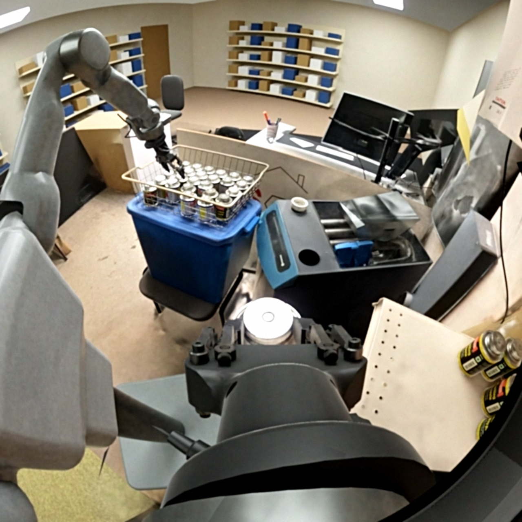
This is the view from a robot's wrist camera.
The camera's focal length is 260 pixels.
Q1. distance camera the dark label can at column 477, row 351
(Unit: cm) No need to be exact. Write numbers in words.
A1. thirty-four centimetres

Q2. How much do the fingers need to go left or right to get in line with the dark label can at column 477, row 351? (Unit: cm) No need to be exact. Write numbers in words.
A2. right: thirty-nine centimetres

